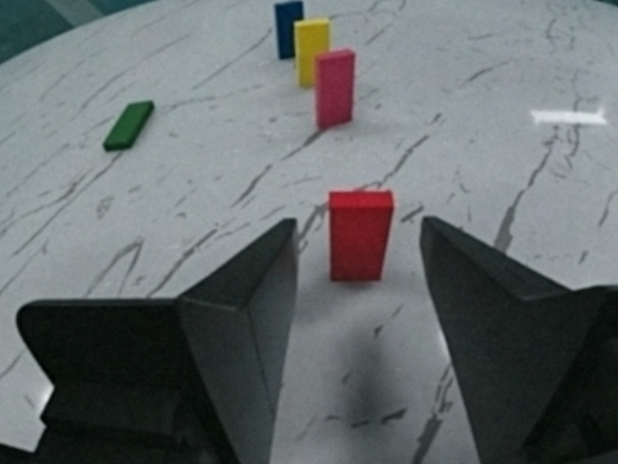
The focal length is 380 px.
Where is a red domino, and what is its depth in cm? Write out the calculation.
Pixel: (352, 219)
Opposite edges: (328, 236), (389, 236)
Apparent size = 389 - 328 = 61 px
Actual size ≈ 2.0 cm
Depth = focal length * actual size / apparent size = 380 * 2.0 / 61 = 12.5 cm
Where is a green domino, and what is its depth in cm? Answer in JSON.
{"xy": [116, 138], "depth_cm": 18.4}
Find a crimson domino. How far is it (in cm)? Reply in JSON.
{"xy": [331, 87], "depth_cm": 17.5}
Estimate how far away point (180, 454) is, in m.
0.044
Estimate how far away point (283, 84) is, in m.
0.222
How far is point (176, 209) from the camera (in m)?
0.164
